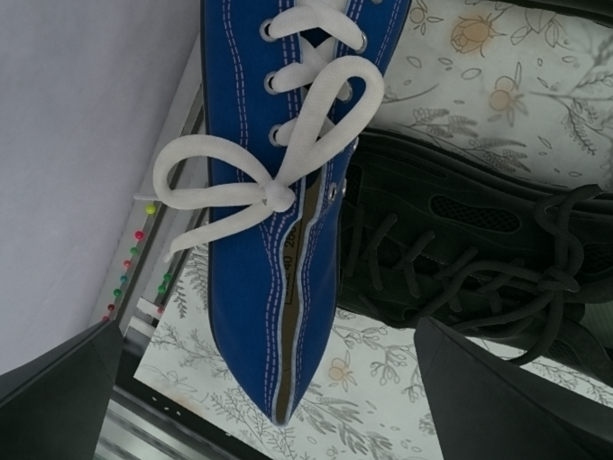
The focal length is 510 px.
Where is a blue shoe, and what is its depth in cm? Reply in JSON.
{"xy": [321, 62], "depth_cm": 17.9}
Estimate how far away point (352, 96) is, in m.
0.186
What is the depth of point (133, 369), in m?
0.410
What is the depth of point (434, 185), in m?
0.248
